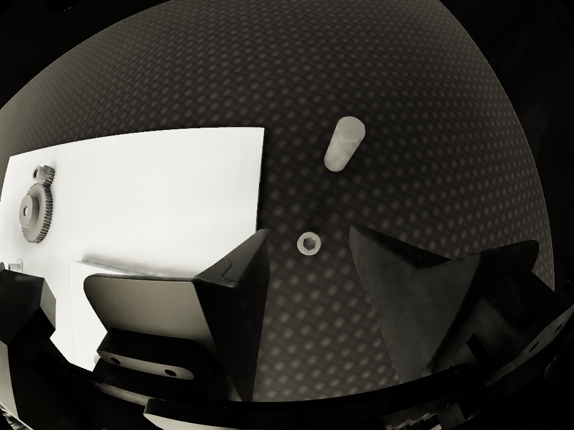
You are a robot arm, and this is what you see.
<question>Please state the horizontal and vertical adjustment that aligns the gripper's axis with point (507, 154). [inches]</question>
<answer>Right: 8.9 in, up: 1.8 in.</answer>
<question>Tell me the distance from the viewpoint to the large grey gear at (41, 218). [inches]</question>
<answer>~5.7 in.</answer>
<question>To have my jaws aim straight at the small grey gear at (45, 173), which way in my camera view: up or down?</question>
<answer>Up.</answer>
<question>Estimate the straight-line distance from the gripper tips to the grey peg at (345, 146). [inches]</question>
<answer>~2.1 in.</answer>
